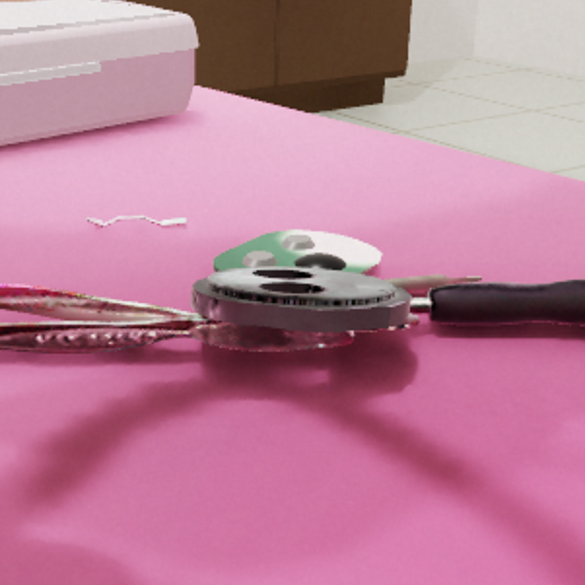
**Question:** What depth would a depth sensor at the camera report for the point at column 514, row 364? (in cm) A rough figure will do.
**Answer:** 16

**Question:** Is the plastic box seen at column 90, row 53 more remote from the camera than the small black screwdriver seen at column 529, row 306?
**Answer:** yes

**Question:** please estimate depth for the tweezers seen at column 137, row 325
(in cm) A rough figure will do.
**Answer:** 15

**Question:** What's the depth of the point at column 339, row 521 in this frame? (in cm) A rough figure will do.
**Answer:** 12

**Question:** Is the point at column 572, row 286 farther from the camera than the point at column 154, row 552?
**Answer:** yes

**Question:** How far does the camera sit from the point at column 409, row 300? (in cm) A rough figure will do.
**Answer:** 15

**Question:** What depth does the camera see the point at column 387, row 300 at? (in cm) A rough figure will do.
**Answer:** 15

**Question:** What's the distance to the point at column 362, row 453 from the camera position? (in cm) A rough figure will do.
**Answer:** 13

